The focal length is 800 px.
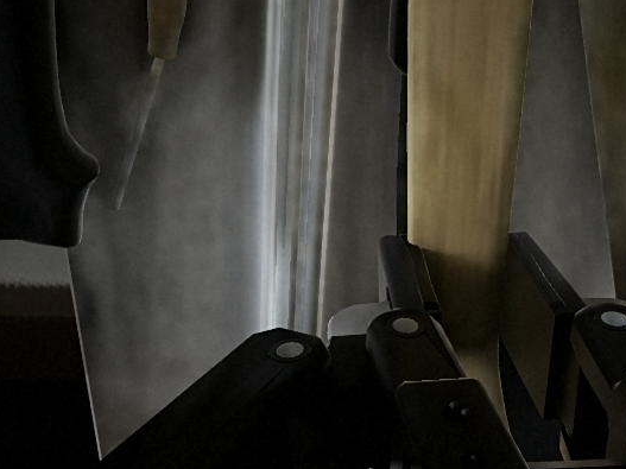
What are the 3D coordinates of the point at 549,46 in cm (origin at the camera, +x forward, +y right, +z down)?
(19.8, 5.9, -4.6)

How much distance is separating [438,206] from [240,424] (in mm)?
69

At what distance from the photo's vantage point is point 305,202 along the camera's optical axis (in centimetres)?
16.8

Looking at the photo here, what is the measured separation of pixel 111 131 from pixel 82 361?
0.061m

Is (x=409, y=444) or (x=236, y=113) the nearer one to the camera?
(x=409, y=444)

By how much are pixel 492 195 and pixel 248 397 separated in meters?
0.070

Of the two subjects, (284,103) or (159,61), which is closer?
(284,103)

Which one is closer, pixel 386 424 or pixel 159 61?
pixel 386 424

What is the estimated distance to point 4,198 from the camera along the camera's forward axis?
0.150 m

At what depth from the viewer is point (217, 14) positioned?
0.624ft

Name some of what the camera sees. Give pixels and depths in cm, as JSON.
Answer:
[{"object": "ice pick", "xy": [160, 48], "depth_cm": 18.5}]

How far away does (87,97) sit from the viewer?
0.200 metres

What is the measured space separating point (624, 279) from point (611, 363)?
7.5cm

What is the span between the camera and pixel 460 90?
14.7cm

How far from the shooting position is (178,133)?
20.5 centimetres

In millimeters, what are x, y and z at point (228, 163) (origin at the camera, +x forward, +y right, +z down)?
(209, -22, -19)

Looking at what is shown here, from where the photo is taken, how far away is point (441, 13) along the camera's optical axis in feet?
0.465

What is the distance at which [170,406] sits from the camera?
0.347 feet
